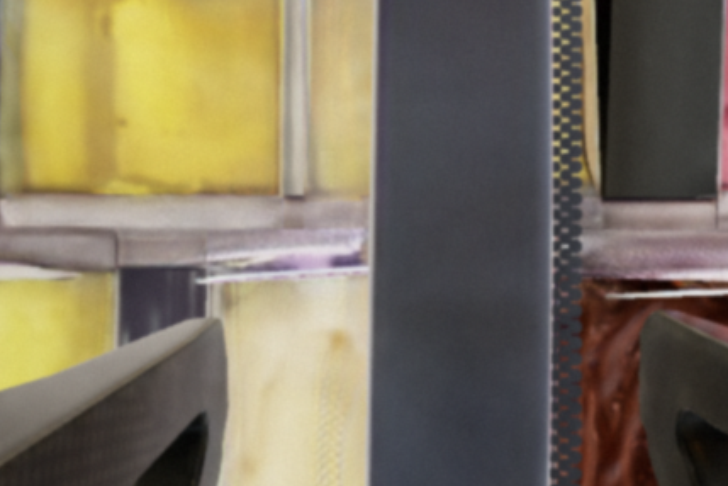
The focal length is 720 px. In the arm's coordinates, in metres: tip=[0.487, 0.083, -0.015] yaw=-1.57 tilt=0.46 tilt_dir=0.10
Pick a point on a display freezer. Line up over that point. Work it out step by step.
Display freezer: at (650, 220)
Where the gripper would land: (426, 331)
Offset right in the image ≈ 0.094 m
Offset up in the image ≈ 0.027 m
Image right, in the arm's axes = (cos(yaw), sin(yaw)) = (cos(-1.57), sin(-1.57)) = (0.001, -1.000)
Image up, in the arm's axes = (-sin(yaw), cos(yaw)) = (1.000, 0.001)
Move = offset right * image right + offset up * image up = 0.094 * (0.001, -1.000) + 0.027 * (1.000, 0.001) = (0.027, -0.094) m
Goal = tip + move = (0.487, 0.083) + (0.027, -0.094) = (0.514, -0.011) m
Length of the move = sqrt(0.027^2 + (-0.094)^2) = 0.098 m
Already lined up (within 0.02 m)? 0.098 >= 0.02, so no
